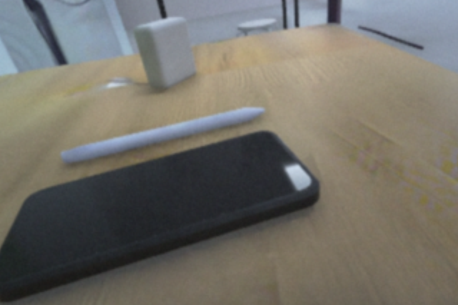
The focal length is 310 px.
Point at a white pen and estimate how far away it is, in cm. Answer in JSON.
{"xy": [98, 149], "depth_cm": 23.6}
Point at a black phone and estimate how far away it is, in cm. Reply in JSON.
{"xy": [261, 165], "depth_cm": 17.7}
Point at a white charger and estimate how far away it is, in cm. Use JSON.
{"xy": [162, 39], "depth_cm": 33.4}
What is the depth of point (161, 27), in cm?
32.9
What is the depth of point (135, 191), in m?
0.174
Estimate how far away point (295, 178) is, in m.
0.163
